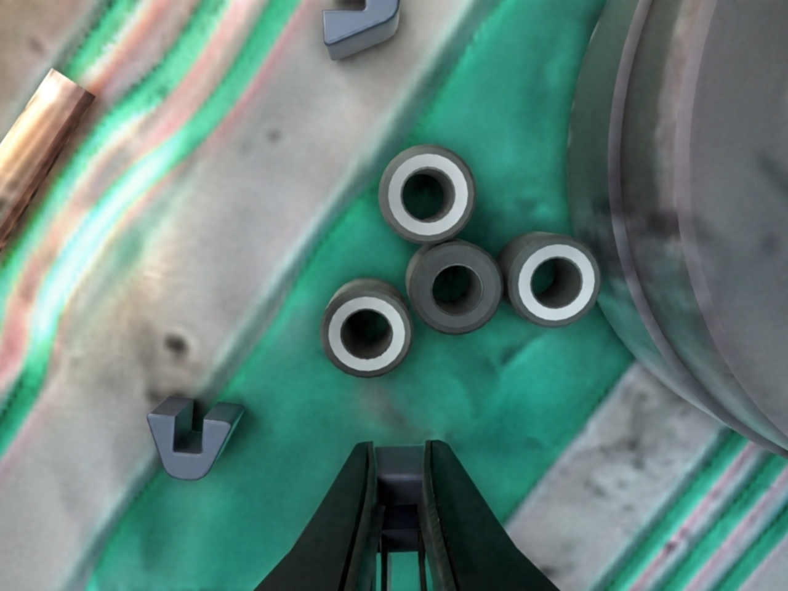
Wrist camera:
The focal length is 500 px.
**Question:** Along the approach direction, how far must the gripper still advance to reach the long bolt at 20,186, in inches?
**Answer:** 1.2

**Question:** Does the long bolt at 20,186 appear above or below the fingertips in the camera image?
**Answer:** above

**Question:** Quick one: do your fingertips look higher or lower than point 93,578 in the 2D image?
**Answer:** higher

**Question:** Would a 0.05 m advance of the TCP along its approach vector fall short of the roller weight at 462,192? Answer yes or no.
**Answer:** no

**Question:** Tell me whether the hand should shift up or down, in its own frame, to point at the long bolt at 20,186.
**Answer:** up

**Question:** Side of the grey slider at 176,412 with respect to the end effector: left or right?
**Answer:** left

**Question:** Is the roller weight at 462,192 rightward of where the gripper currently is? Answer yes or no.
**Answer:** yes

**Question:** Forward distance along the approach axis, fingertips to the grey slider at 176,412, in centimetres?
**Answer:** 1.6

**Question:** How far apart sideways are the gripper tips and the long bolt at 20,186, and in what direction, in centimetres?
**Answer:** left by 7.6

